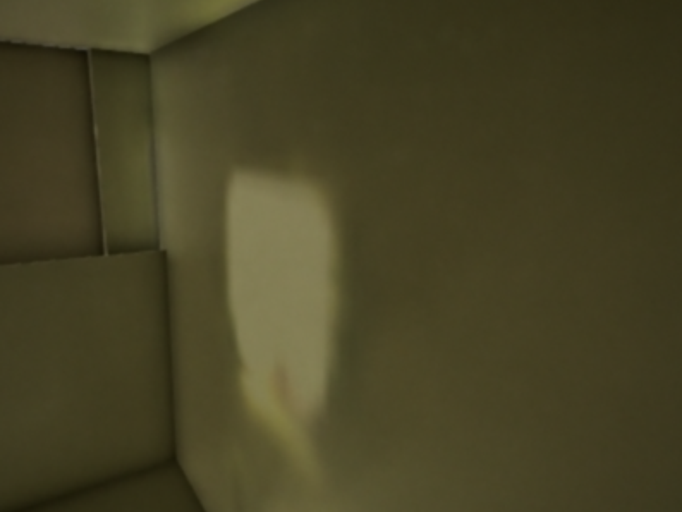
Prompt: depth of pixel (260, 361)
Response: roughly 217 millimetres

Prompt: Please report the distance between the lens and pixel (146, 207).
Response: roughly 331 millimetres

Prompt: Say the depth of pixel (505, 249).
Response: roughly 104 millimetres

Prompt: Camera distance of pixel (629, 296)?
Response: roughly 84 millimetres

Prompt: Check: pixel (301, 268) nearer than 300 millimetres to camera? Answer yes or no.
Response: yes

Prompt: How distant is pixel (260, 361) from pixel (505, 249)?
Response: roughly 141 millimetres

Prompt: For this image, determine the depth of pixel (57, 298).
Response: roughly 295 millimetres

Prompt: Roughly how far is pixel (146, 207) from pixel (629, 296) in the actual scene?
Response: roughly 307 millimetres

